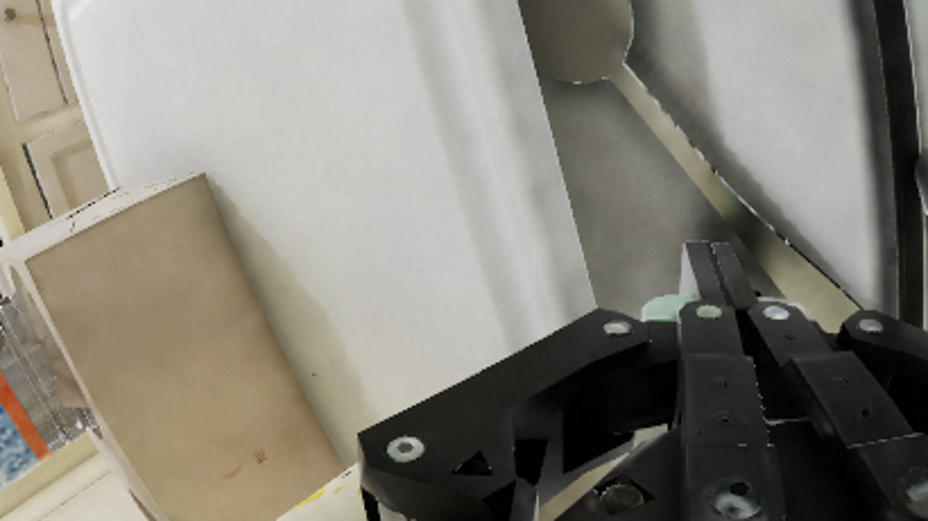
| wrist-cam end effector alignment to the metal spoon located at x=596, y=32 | left 2.9 centimeters, up 6.2 centimeters |
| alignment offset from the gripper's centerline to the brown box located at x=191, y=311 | left 17.1 centimeters, down 3.3 centimeters |
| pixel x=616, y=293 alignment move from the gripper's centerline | left 2.1 centimeters, down 1.5 centimeters |
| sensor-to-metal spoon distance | 15.8 centimeters |
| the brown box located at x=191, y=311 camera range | 20.7 centimeters |
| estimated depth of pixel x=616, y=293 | 19.2 centimeters |
